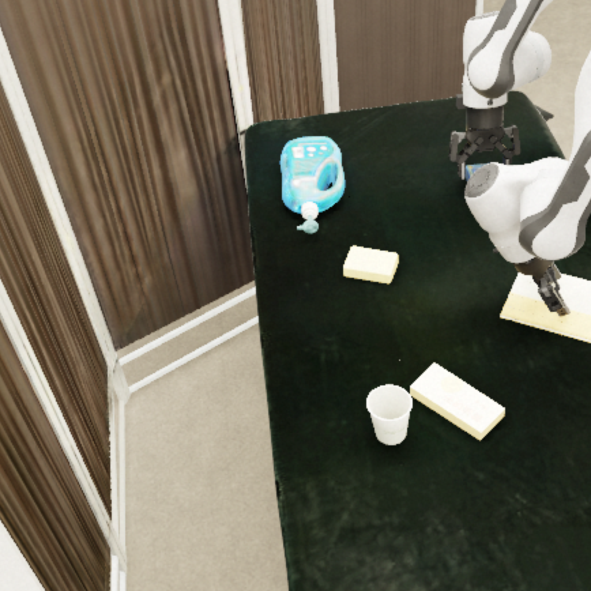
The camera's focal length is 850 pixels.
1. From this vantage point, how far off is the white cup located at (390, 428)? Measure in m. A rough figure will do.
Maybe 1.4 m.
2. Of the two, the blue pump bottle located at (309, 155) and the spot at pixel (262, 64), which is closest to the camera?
The blue pump bottle located at (309, 155) is nearer.
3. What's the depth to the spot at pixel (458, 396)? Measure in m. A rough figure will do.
Approximately 1.4 m.
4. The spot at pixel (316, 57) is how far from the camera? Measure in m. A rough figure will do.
Somewhere near 2.6 m.
